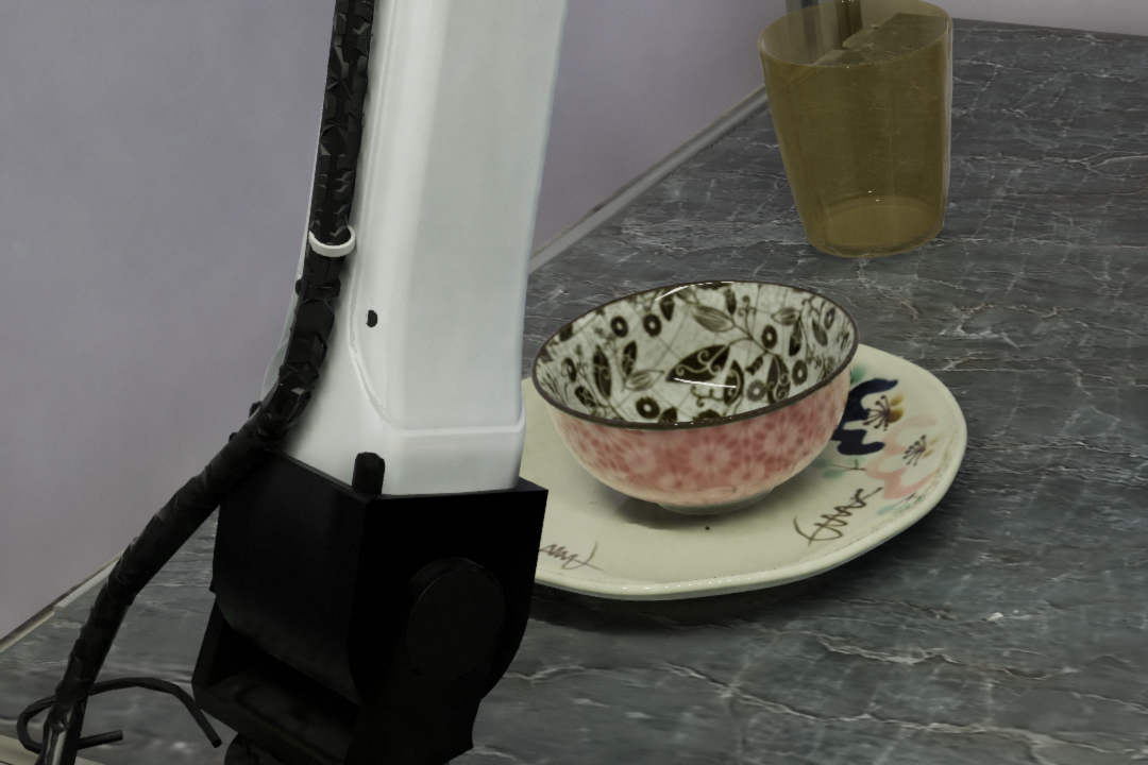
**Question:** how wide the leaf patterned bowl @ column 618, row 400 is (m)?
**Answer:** 0.11

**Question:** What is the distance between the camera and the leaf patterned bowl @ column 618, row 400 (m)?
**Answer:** 1.16

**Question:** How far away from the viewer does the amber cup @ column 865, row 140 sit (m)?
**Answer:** 1.29

